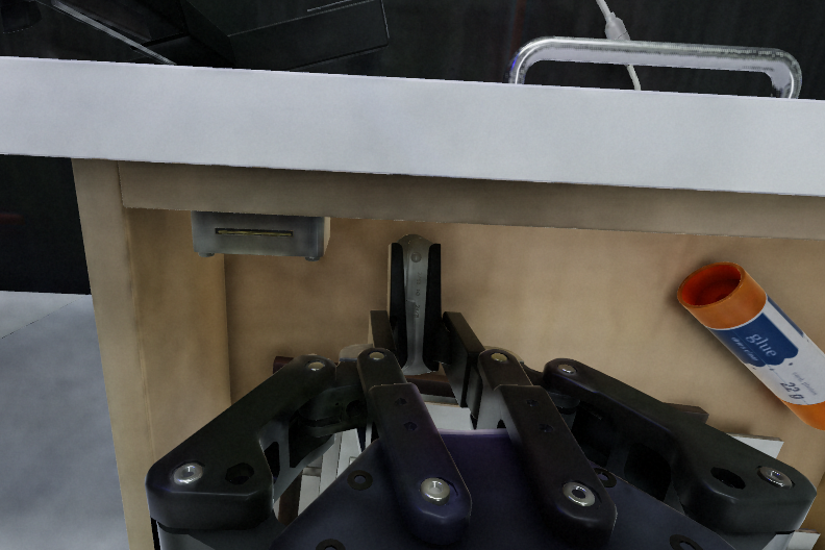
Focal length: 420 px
How far should I advance the hand so its fingertips are level with point column 801, row 288?
Answer:
About 0.029 meters, forward only.
From the wrist camera's point of view, how high or low is point column 801, row 288 relative to the gripper's aim?
Answer:
Target offset 0.007 meters up.
From the wrist cam's point of view, where is point column 585, row 300 relative to the gripper's aim, horizontally and vertically?
Answer:
Move 0.091 meters right and 0.000 meters up.
How far are the pincers' tips from point column 230, row 299?
Answer:
I estimate 0.093 meters.
Does point column 801, row 288 lie left or right of the jaws?
Answer:
From what I can see, right.
